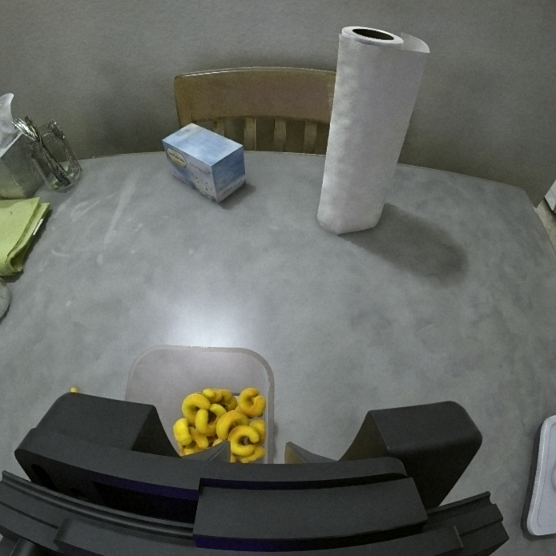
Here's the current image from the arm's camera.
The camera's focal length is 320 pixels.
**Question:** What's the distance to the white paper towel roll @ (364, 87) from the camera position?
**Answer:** 0.26 m

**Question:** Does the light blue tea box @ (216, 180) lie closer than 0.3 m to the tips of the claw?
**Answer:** no

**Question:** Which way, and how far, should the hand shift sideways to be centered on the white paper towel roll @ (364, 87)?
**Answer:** 0.10 m to the right

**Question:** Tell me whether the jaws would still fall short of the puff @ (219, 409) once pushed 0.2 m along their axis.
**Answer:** no

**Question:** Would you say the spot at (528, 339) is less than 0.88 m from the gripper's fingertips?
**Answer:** yes

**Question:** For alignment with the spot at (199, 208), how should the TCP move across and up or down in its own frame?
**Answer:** 0.10 m to the left, 0.06 m up

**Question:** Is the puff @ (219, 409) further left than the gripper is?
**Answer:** yes

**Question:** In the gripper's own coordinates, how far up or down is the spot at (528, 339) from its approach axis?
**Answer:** 0.08 m down

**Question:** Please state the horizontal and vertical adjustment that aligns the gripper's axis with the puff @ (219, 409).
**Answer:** 0.04 m to the left, 0.09 m down

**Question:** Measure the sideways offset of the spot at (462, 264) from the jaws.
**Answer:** 0.31 m to the right

